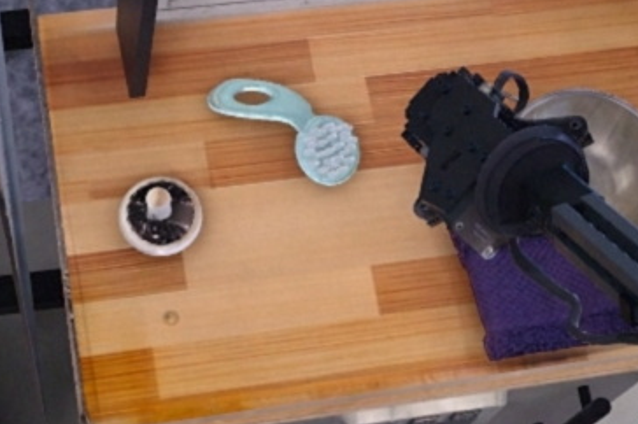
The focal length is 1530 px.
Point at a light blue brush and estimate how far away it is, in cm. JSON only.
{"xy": [326, 135], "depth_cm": 92.0}
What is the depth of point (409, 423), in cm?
102.5
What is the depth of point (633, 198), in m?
0.891
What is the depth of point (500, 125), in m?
0.661
